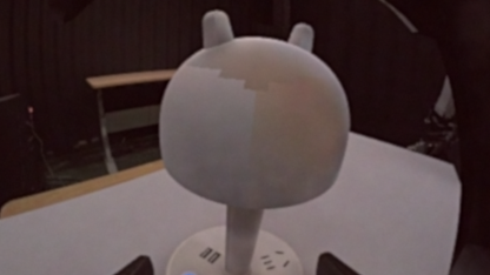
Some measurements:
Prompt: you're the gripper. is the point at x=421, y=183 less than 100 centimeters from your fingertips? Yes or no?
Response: yes

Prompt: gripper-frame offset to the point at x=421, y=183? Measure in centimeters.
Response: right 35.8 centimeters, down 9.5 centimeters, forward 18.3 centimeters

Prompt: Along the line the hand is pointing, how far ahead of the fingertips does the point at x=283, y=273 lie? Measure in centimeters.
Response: approx. 4.2 centimeters

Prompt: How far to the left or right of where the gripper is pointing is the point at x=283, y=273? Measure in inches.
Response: right 1.6 inches

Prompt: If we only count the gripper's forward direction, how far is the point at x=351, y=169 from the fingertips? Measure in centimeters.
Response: approx. 25.8 centimeters

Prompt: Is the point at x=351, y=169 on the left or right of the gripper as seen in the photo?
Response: right

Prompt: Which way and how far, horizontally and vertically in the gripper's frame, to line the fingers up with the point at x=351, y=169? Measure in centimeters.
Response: right 22.5 centimeters, down 8.7 centimeters

